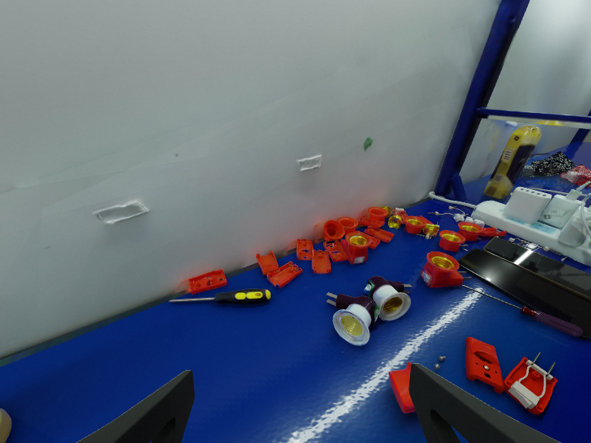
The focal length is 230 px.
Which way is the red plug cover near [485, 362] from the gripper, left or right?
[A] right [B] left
[A]
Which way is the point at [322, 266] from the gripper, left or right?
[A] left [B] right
[B]
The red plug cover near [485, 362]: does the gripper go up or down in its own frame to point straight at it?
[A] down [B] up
[A]
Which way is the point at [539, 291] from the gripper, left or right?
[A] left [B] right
[B]
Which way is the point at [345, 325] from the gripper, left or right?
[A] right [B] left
[A]
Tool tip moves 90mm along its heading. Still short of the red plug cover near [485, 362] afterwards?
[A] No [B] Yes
[B]
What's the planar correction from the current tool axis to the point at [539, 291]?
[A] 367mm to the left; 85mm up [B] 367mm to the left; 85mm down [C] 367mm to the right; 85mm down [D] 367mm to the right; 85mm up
[C]
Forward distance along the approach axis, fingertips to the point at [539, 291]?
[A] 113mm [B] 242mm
[B]
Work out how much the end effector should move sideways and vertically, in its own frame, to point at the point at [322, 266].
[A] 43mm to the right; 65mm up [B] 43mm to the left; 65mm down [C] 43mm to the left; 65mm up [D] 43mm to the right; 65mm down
[D]
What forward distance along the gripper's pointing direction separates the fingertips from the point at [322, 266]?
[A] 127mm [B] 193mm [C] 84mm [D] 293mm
[D]
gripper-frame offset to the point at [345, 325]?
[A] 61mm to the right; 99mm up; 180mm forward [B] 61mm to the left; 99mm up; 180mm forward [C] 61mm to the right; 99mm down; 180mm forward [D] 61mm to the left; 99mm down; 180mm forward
[C]
